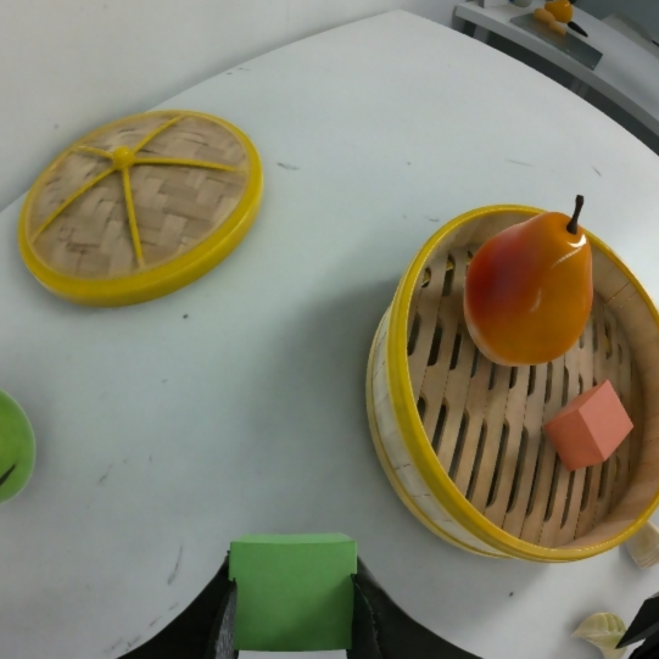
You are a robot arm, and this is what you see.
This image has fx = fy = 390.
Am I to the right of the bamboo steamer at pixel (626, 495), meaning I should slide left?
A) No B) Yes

A

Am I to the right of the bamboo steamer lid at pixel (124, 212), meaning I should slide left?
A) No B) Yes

B

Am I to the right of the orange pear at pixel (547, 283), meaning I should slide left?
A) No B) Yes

A

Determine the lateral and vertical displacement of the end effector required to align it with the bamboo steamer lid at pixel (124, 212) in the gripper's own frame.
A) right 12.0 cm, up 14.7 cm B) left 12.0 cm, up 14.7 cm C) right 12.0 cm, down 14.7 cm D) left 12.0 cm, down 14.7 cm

B

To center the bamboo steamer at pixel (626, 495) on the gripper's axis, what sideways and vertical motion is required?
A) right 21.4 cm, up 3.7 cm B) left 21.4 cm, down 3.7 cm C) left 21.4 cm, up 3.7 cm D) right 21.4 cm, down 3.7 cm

D

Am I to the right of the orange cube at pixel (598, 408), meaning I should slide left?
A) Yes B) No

B

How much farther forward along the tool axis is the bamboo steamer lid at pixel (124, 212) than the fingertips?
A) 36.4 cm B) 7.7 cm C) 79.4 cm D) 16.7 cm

D

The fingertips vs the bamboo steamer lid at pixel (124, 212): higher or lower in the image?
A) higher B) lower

B

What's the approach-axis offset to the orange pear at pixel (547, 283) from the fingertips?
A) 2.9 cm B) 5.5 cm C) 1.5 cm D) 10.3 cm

B

